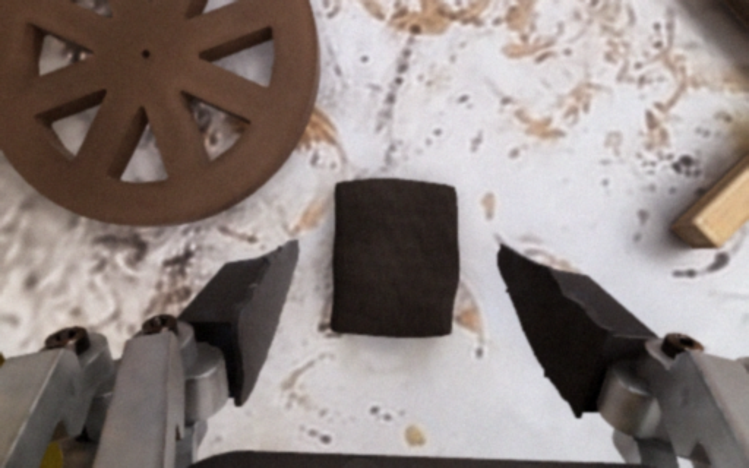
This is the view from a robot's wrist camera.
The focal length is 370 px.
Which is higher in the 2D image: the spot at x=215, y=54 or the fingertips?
the spot at x=215, y=54

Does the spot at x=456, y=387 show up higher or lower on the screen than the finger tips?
lower

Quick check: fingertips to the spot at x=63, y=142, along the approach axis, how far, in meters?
approx. 0.026 m

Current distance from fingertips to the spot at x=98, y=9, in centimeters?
approx. 15.4 cm

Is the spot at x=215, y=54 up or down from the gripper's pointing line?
up

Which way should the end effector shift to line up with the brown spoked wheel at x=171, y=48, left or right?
left

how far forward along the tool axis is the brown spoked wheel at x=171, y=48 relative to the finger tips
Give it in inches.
approx. 1.2 in

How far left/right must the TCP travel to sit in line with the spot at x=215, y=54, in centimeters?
7.0 cm to the left

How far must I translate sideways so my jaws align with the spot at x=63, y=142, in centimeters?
13.1 cm to the left

